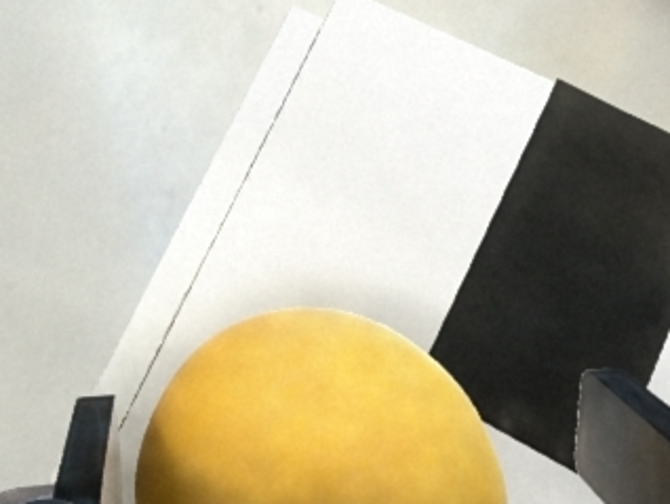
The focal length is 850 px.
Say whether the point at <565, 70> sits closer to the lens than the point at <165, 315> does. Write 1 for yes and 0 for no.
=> 0
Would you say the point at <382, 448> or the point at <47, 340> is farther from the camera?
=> The point at <47, 340>.
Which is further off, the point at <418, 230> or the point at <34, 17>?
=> The point at <34, 17>.
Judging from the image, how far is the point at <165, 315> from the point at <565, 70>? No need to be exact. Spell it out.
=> One hundred seven centimetres.
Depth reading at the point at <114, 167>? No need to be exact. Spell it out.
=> One hundred four centimetres.
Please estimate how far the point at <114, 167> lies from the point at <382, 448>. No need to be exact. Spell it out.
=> Ninety-six centimetres.
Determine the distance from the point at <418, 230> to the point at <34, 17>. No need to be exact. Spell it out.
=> Ninety-nine centimetres.
